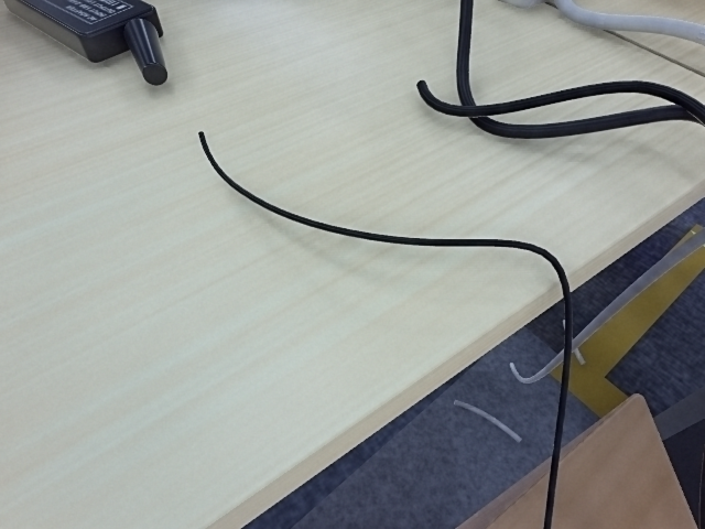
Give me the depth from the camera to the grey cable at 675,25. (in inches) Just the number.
9.9
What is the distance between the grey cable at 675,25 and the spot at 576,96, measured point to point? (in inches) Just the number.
4.1
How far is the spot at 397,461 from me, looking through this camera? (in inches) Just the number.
32.7
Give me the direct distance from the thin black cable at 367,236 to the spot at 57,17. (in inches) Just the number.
9.1
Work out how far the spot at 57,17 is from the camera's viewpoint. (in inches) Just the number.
9.9
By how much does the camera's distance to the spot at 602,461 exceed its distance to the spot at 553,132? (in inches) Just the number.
2.0
